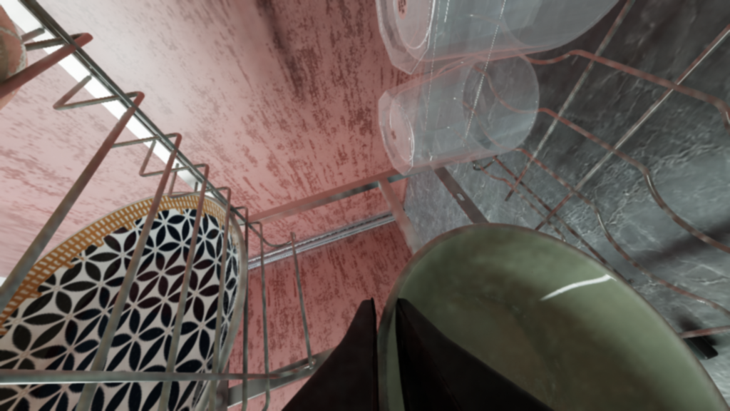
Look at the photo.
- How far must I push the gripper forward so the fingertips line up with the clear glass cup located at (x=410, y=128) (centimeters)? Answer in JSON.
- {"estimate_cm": 7.9}
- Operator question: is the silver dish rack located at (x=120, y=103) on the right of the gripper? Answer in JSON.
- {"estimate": false}
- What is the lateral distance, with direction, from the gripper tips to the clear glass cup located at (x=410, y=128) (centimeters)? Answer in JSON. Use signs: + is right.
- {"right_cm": 2.2}
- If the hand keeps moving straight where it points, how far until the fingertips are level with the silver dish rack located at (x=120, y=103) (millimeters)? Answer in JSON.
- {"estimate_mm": 94}
